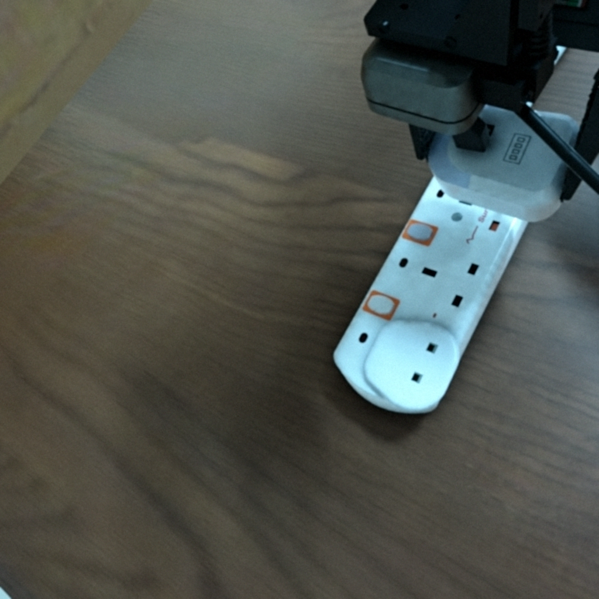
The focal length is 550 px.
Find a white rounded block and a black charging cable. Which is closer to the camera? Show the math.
White rounded block: pixel (423, 378), depth: about 30.3 cm
Black charging cable: pixel (560, 149), depth: about 17.8 cm
Depths: 17.8 < 30.3
Closer to the camera: black charging cable
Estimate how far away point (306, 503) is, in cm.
32.0
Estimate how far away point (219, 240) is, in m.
0.42
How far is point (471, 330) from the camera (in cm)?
32.6
